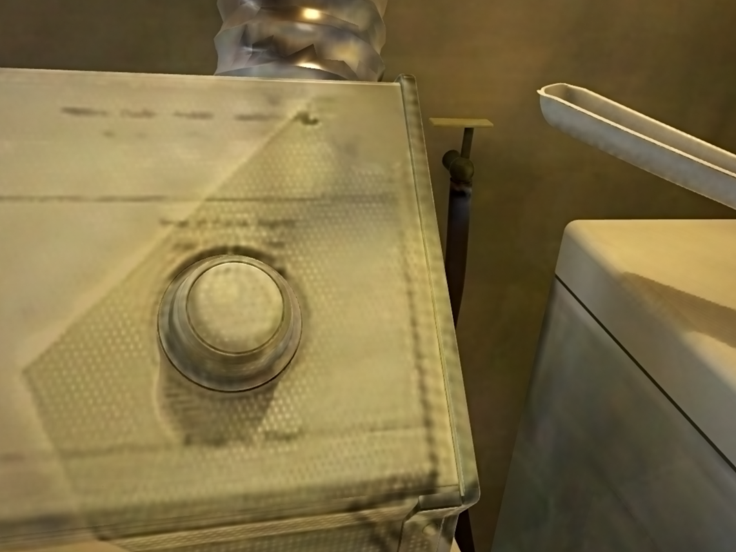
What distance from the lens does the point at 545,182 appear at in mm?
749

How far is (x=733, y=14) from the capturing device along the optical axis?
71.9 centimetres

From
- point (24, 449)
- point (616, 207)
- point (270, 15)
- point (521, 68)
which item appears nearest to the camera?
point (24, 449)

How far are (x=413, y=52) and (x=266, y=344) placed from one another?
44.2 centimetres

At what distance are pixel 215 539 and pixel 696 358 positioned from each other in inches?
8.17

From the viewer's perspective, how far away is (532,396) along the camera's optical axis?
0.490m

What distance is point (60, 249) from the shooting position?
0.924 feet

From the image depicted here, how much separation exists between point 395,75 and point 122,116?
38.9 centimetres

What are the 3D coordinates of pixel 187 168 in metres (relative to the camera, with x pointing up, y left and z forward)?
(0.040, 0.067, 0.303)

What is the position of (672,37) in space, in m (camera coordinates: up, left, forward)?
(0.212, -0.270, 0.713)

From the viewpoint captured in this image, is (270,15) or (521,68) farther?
(521,68)

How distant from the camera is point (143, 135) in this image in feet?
0.994

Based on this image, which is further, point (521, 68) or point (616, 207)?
point (616, 207)

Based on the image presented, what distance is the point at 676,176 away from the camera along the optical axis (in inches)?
13.55

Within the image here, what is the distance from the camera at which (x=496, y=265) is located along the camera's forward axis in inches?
30.66

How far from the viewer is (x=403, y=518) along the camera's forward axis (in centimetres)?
30.2

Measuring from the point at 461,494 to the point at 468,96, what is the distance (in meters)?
0.465
